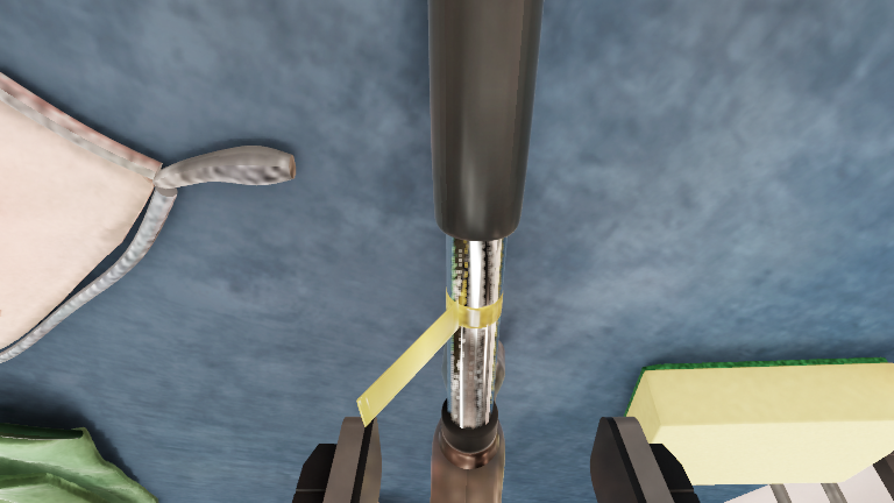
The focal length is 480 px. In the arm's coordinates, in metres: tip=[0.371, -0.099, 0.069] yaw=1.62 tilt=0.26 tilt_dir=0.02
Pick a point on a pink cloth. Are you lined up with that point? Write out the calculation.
Pink cloth: at (103, 193)
Where the gripper would land: (484, 385)
Error right in the picture ≈ -0.101 m
Error up in the picture ≈ 0.029 m
Picture right, in the arm's axes = (cos(yaw), sin(yaw)) = (cos(1.62), sin(1.62)) = (-0.049, 0.999)
Picture up, in the arm's axes = (-sin(yaw), cos(yaw)) = (-0.999, -0.049)
Move = error right * picture right + error up * picture up = -0.101 * (-0.049, 0.999) + 0.029 * (-0.999, -0.049) = (-0.024, -0.102) m
New position = tip + move = (0.371, -0.099) + (-0.024, -0.102) = (0.347, -0.201) m
Distance to move = sqrt((-0.024)^2 + (-0.102)^2) = 0.105 m
Lined up (within 0.02 m)? 0.105 >= 0.02, so no
